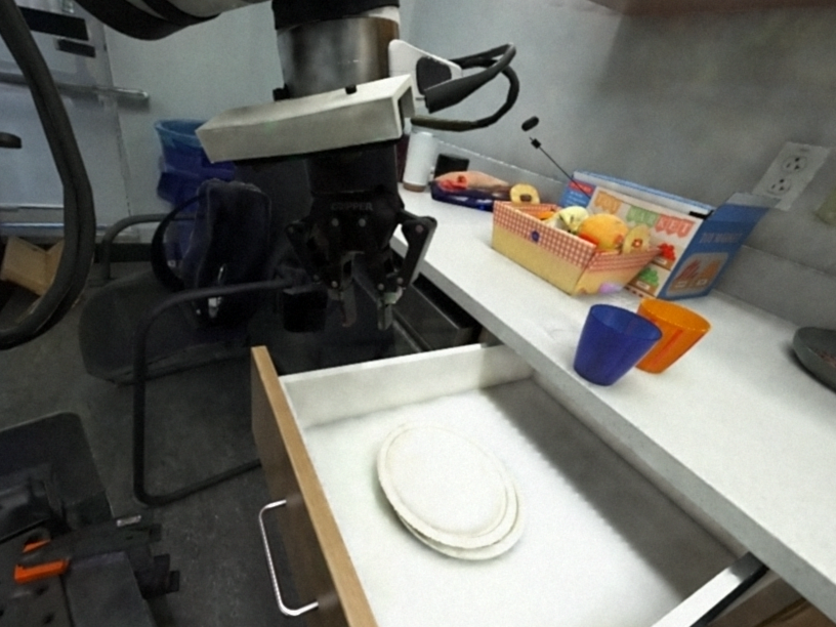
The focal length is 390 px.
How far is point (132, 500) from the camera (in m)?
1.15
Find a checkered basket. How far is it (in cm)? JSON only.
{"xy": [515, 223], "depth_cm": 76.5}
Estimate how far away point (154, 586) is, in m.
0.39
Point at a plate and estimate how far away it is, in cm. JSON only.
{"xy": [417, 453], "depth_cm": 51.7}
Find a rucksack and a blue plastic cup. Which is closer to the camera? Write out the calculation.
Rucksack: at (212, 258), depth ~ 100.6 cm
Blue plastic cup: at (616, 340), depth ~ 42.6 cm
Comparison: 42.6 < 100.6
Answer: blue plastic cup
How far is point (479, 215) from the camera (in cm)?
109.2
